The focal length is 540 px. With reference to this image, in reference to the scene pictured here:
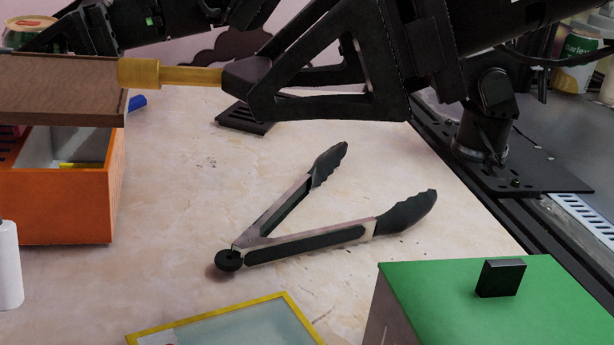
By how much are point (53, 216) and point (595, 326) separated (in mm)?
393

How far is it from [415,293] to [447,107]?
1.955ft

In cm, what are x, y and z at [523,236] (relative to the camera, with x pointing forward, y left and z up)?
(54.8, -21.9, -6.5)

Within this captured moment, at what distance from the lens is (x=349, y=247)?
498 millimetres

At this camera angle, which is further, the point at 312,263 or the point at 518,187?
the point at 518,187

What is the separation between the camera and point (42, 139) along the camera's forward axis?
0.511 m

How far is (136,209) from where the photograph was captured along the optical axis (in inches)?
20.04

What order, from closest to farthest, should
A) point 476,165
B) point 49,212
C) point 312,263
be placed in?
1. point 49,212
2. point 312,263
3. point 476,165

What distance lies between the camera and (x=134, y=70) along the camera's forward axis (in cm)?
29.0

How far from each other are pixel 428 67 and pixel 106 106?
10.66 inches

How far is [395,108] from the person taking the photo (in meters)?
0.265

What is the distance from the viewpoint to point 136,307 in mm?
397

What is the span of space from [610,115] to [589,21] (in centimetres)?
74.7

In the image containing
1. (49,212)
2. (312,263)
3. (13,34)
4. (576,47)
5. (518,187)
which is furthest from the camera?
(576,47)

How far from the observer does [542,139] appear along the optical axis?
0.798m

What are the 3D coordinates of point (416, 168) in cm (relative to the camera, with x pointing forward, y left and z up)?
(66.3, -13.4, 0.4)

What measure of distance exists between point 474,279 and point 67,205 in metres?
0.311

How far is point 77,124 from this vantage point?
1.315ft

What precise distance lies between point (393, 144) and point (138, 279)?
1.325ft

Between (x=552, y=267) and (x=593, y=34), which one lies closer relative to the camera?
(x=552, y=267)

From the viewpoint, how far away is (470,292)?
0.337 m

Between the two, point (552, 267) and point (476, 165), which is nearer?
point (552, 267)

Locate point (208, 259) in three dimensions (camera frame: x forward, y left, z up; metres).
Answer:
(0.456, 0.083, -0.073)
